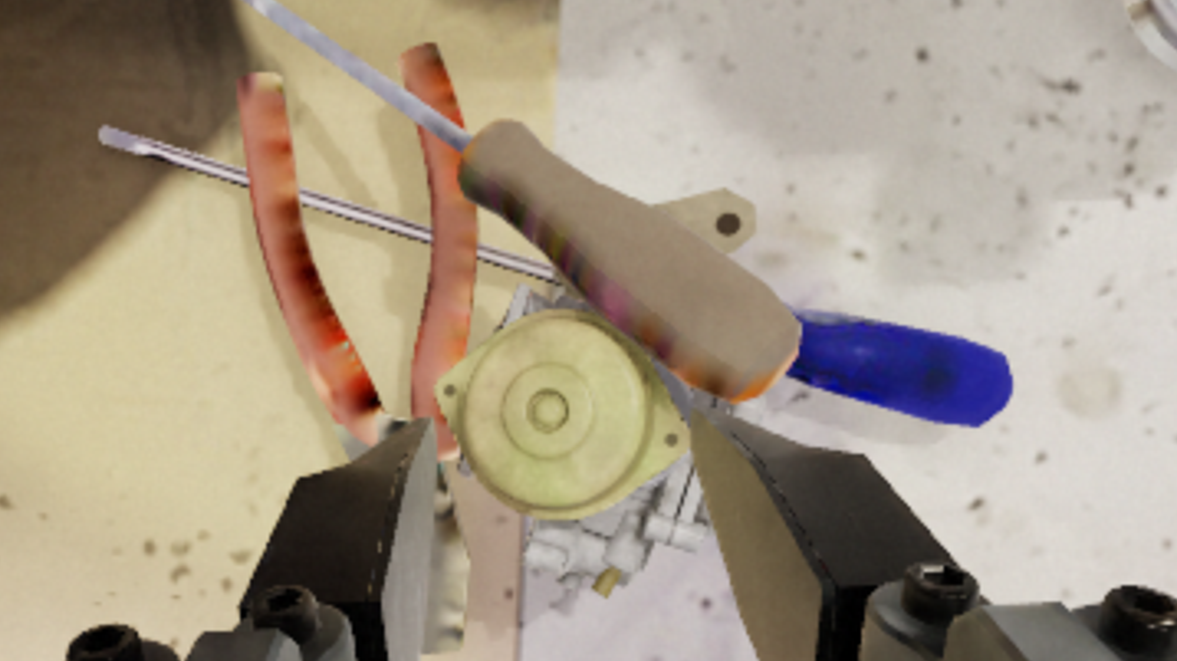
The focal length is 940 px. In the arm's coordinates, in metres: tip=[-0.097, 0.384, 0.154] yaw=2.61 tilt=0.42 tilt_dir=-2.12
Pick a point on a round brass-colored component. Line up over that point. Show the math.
Round brass-colored component: at (603, 439)
Spot straight below the gripper: (544, 440)
Error right in the picture ≈ 0.014 m
Error up in the picture ≈ 0.000 m
Picture right, in the arm's axes = (cos(yaw), sin(yaw)) = (cos(2.61), sin(2.61)) = (-0.862, 0.507)
Picture up, in the arm's axes = (-sin(yaw), cos(yaw)) = (-0.507, -0.862)
Move = error right × picture right + error up × picture up = 0.014 × (-0.862, 0.507) + 0.000 × (-0.507, -0.862) = (-0.012, 0.007) m
Target = tip + move = (-0.097, 0.384) + (-0.012, 0.007) = (-0.109, 0.391) m
Distance to move = √((-0.012)² + 0.007²) = 0.014 m
Lined up already (within 0.02 m)? 0.014 < 0.02, so yes
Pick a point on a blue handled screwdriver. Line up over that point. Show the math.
Blue handled screwdriver: at (958, 379)
Spot straight below the gripper: (544, 440)
Error right in the picture ≈ 0.122 m
Error up in the picture ≈ 0.013 m
Picture right, in the arm's axes = (cos(yaw), sin(yaw)) = (cos(2.61), sin(2.61)) = (-0.862, 0.507)
Picture up, in the arm's axes = (-sin(yaw), cos(yaw)) = (-0.507, -0.862)
Move = error right × picture right + error up × picture up = 0.122 × (-0.862, 0.507) + 0.013 × (-0.507, -0.862) = (-0.112, 0.051) m
Target = tip + move = (-0.097, 0.384) + (-0.112, 0.051) = (-0.209, 0.435) m
Distance to move = √((-0.112)² + 0.051²) = 0.123 m
Lined up already (within 0.02 m)? 0.123 ≥ 0.02, so no
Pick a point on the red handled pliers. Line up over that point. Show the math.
Red handled pliers: at (350, 383)
Spot straight below the gripper: (544, 440)
Error right in the picture ≈ -0.057 m
Error up in the picture ≈ 0.021 m
Picture right, in the arm's axes = (cos(yaw), sin(yaw)) = (cos(2.61), sin(2.61)) = (-0.862, 0.507)
Picture up, in the arm's axes = (-sin(yaw), cos(yaw)) = (-0.507, -0.862)
Move = error right × picture right + error up × picture up = -0.057 × (-0.862, 0.507) + 0.021 × (-0.507, -0.862) = (0.038, -0.047) m
Target = tip + move = (-0.097, 0.384) + (0.038, -0.047) = (-0.059, 0.337) m
Distance to move = √(0.038² + (-0.047)²) = 0.060 m
Lined up already (within 0.02 m)? 0.060 ≥ 0.02, so no
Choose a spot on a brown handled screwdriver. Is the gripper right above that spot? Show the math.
Brown handled screwdriver: at (646, 304)
Spot straight below the gripper: (544, 440)
Error right in the picture ≈ 0.024 m
Error up in the picture ≈ 0.029 m
Picture right, in the arm's axes = (cos(yaw), sin(yaw)) = (cos(2.61), sin(2.61)) = (-0.862, 0.507)
Picture up, in the arm's axes = (-sin(yaw), cos(yaw)) = (-0.507, -0.862)
Move = error right × picture right + error up × picture up = 0.024 × (-0.862, 0.507) + 0.029 × (-0.507, -0.862) = (-0.035, -0.013) m
Target = tip + move = (-0.097, 0.384) + (-0.035, -0.013) = (-0.132, 0.371) m
Distance to move = √((-0.035)² + (-0.013)²) = 0.037 m
Lined up (within 0.02 m)? 0.037 ≥ 0.02, so no
